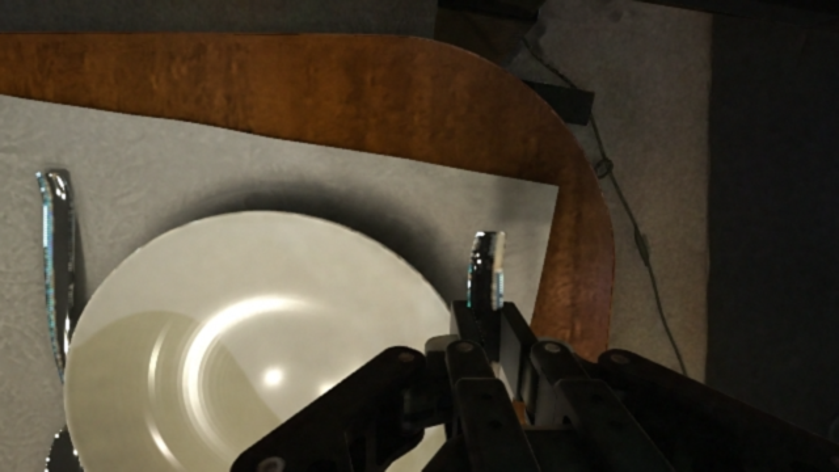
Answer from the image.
- Identify whether the silver spoon seen at <54, 260> is left or right of the gripper in the image. Use a full sentence.
- For alignment with the silver spoon seen at <54, 260>, the direction of travel is left.
- My hand camera: how far up or down to the silver spoon seen at <54, 260> from my aim? Use a full sentence.
- In the gripper's frame, the silver spoon seen at <54, 260> sits relative to its pointing line, up or down, at 1.0 centimeters up.
- Is the silver spoon seen at <54, 260> beyond where the jaws end up after a 10 centimeters advance along their pointing direction? (yes/no)
- No.
